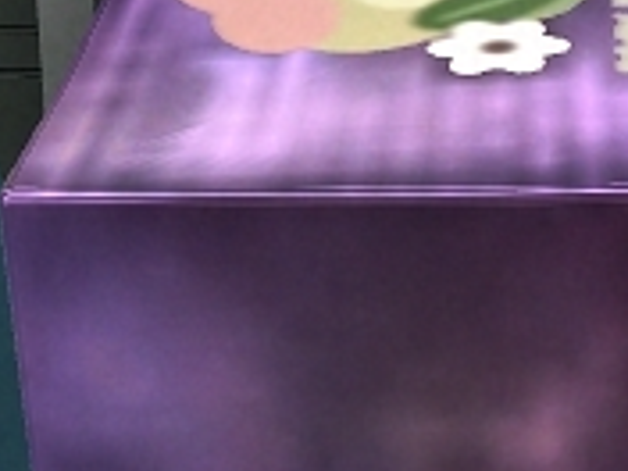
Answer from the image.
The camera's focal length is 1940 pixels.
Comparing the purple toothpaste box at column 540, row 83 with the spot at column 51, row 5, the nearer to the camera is the purple toothpaste box at column 540, row 83.
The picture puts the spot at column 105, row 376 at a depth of 140 mm.
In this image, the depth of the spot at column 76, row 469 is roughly 144 mm.
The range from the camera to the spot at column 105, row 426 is 142 mm.
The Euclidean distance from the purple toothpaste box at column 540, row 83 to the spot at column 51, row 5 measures 52 mm.
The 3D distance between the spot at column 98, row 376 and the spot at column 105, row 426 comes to 4 mm.
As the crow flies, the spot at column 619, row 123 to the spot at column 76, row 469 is 47 mm.
